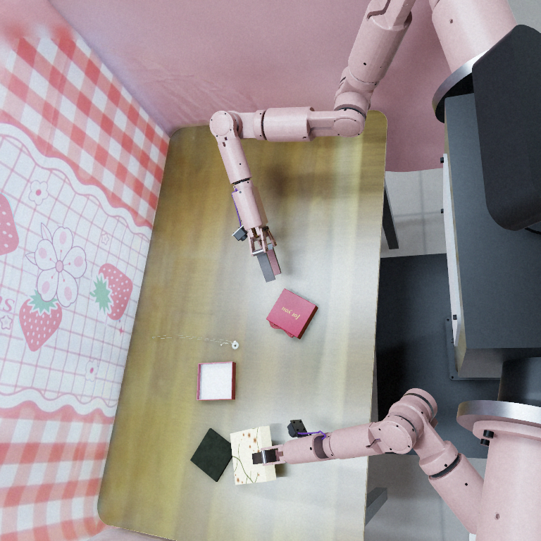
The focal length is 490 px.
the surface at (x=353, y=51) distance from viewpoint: 83.7 centimeters.
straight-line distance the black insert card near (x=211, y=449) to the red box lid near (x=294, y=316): 34.0 centimeters.
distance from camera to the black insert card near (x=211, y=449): 105.7 centimeters.
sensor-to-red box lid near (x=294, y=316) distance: 107.1 centimeters.
